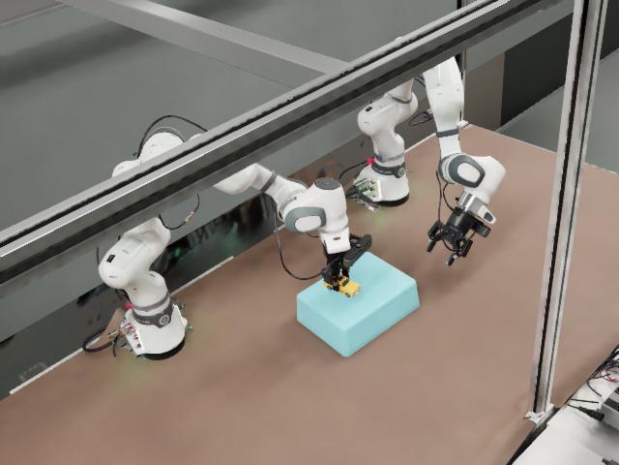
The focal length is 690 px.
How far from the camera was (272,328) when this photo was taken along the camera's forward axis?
2.166 meters

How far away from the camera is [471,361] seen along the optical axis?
6.461 feet

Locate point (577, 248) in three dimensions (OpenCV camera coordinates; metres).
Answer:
(0.902, 0.054, 2.321)

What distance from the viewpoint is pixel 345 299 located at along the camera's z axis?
6.841 ft

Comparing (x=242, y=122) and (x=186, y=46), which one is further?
(x=186, y=46)

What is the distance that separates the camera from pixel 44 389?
2060 millimetres

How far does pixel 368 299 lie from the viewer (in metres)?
2.074

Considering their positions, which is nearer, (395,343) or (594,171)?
(395,343)

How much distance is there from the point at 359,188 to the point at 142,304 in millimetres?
1040

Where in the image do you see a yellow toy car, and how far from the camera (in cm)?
(344, 286), 204.0 cm

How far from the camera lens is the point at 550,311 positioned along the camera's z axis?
5.142ft

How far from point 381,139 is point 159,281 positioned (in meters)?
0.958

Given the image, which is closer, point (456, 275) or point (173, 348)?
point (173, 348)

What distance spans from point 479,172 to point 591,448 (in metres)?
0.836

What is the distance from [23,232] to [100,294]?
224.6 centimetres

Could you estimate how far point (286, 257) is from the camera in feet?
8.049

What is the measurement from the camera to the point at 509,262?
2302 mm

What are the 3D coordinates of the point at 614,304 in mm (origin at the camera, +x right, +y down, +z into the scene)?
(924, 218, 2091)
